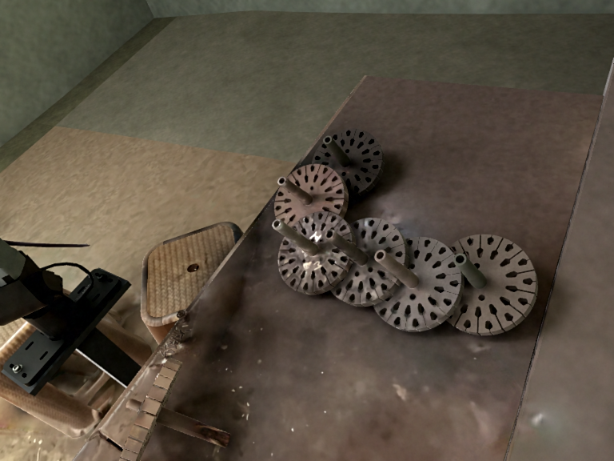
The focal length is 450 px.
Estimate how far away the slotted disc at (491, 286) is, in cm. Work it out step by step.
Actual size ≈ 12.6 cm
Edge pixels: (491, 335), (493, 235)
Apparent size = √((493 − 491)² + (335 − 235)²) = 100 px
Distance = focal length × actual size ÷ apparent size = 450 × 12.6 ÷ 100 = 56.7 cm
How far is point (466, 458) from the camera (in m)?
0.47
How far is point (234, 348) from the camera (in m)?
0.63
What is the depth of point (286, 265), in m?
0.68
